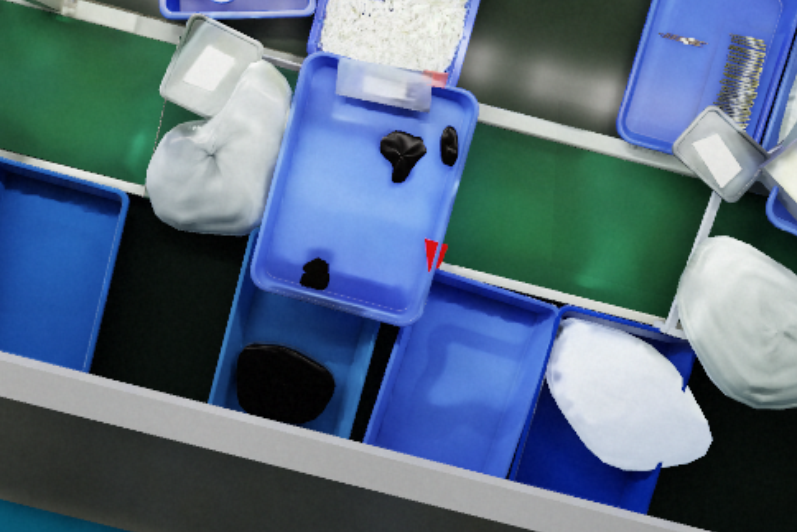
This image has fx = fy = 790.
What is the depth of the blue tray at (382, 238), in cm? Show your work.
True size ≈ 48.9 cm
Opposite edges: (335, 309), (396, 66)
Size in pixels = √((396 - 335)² + (309 - 66)²) = 251 px
Depth = focal length × true size / size in pixels = 790 × 48.9 / 251 = 153.9 cm
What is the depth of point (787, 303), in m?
1.511
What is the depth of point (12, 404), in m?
2.494
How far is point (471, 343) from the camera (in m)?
1.689
